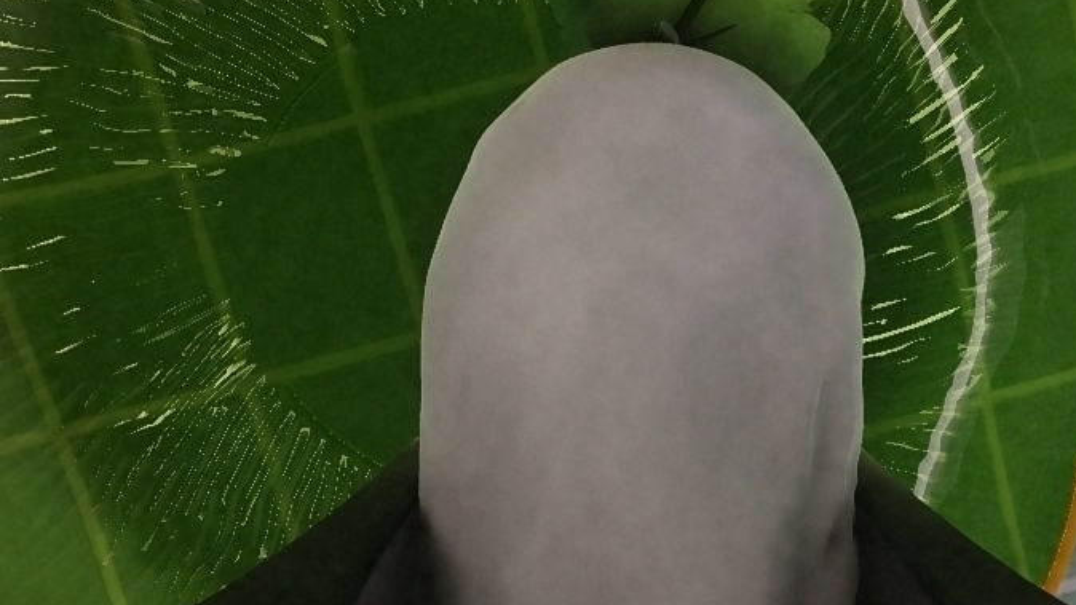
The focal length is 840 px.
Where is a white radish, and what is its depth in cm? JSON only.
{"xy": [688, 474], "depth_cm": 8.4}
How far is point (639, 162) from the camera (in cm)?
8.7
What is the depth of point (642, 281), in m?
0.083
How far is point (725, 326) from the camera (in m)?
0.084
